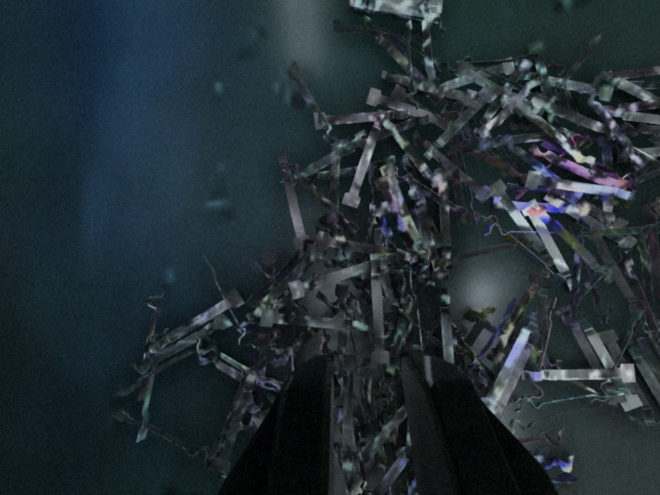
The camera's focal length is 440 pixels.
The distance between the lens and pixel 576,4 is 15.4 cm.
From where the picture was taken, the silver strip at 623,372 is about 12.6 cm away.
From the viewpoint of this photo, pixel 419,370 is 8.4 cm away.
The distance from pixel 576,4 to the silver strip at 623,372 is 12.8 cm.
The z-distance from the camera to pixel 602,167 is 13.7 cm.
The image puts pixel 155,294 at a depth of 14.3 cm.
